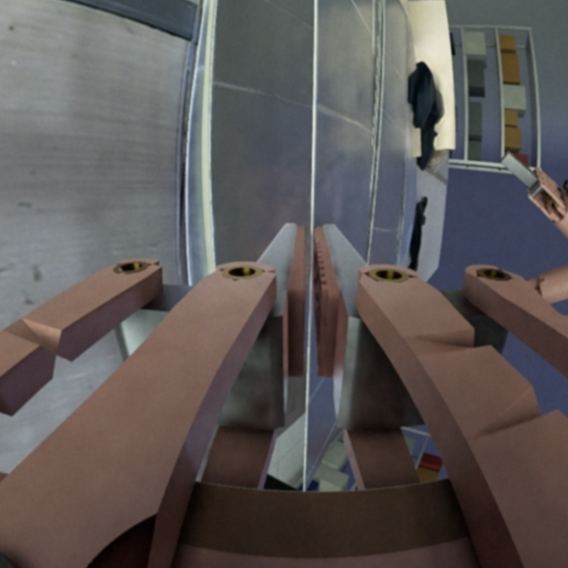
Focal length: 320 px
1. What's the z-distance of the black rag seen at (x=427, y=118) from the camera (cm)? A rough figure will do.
It's about 42 cm away.
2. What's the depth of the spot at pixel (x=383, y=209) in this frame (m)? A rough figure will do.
0.29 m, roughly.
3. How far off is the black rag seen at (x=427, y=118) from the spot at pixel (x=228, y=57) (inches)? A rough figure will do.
Straight line: 17 in.
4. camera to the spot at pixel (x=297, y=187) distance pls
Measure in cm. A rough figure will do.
I'd say 20 cm.
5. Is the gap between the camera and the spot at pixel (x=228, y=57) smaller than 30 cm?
Yes.
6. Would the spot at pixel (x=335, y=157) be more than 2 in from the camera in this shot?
Yes.
